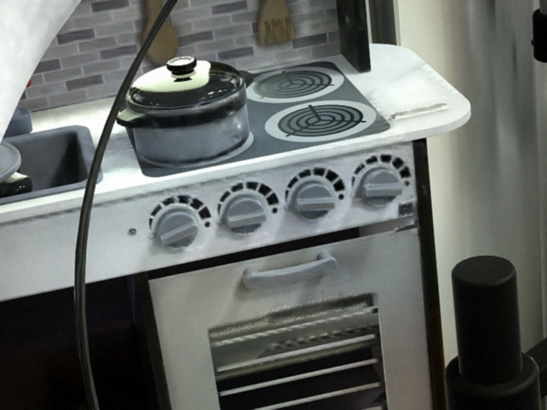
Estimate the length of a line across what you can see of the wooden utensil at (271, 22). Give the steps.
Physical size ≈ 4.3 cm
Opposite edges: (257, 22), (294, 22)
Size in the image = 294 - 257 = 37 px
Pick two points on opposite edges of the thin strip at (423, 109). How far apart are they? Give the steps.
Physical size ≈ 6.4 cm
Opposite edges: (390, 117), (447, 104)
Size in the image = √((447 - 390)² + (117 - 104)²) = 58 px
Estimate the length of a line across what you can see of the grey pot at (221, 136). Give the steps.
Physical size ≈ 11.7 cm
Opposite edges: (134, 135), (246, 109)
Size in the image = √((246 - 134)² + (135 - 109)²) = 115 px
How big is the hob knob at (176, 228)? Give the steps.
Physical size ≈ 4.1 cm
Opposite edges: (169, 210), (184, 247)
Size in the image = √((184 - 169)² + (247 - 210)²) = 40 px
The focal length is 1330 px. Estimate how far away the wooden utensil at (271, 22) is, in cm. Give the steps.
Distance from the camera = focal length × physical size / size in the image = 1330 × 4.3 / 37 = 154.6 cm
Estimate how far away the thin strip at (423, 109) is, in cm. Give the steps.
Distance from the camera = focal length × physical size / size in the image = 1330 × 6.4 / 58 = 146.8 cm
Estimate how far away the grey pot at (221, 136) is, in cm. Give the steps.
Distance from the camera = focal length × physical size / size in the image = 1330 × 11.7 / 115 = 135.3 cm
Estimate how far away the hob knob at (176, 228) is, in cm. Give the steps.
Distance from the camera = focal length × physical size / size in the image = 1330 × 4.1 / 40 = 136.3 cm
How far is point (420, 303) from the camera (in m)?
1.441
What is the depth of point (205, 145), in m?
1.324
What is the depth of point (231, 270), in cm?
137.9
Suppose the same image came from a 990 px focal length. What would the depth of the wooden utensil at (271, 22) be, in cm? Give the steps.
Distance from the camera = focal length × physical size / size in the image = 990 × 4.3 / 37 = 115.1 cm
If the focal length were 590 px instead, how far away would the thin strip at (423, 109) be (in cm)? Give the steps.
Distance from the camera = focal length × physical size / size in the image = 590 × 6.4 / 58 = 65.1 cm
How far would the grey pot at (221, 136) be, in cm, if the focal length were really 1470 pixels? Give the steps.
Distance from the camera = focal length × physical size / size in the image = 1470 × 11.7 / 115 = 149.6 cm
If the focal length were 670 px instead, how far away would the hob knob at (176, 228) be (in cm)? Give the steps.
Distance from the camera = focal length × physical size / size in the image = 670 × 4.1 / 40 = 68.7 cm
